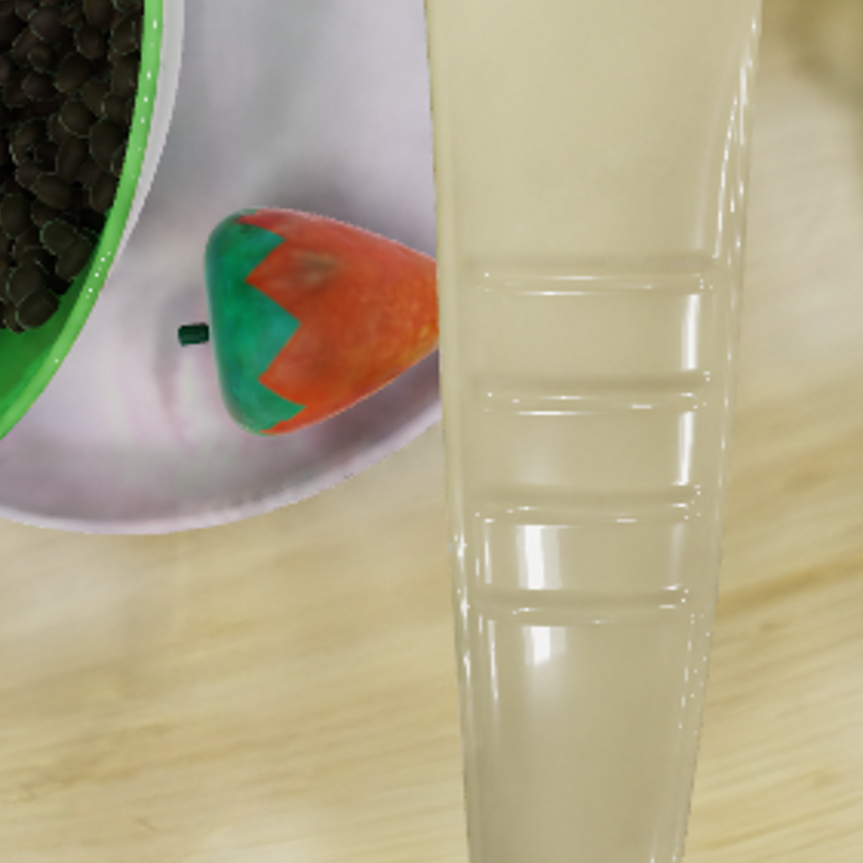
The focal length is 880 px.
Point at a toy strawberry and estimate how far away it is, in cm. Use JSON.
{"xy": [314, 324], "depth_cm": 14.6}
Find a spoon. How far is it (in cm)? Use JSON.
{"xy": [566, 397], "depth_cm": 5.8}
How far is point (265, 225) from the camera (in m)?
0.149
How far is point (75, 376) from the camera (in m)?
0.188
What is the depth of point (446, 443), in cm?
6.2
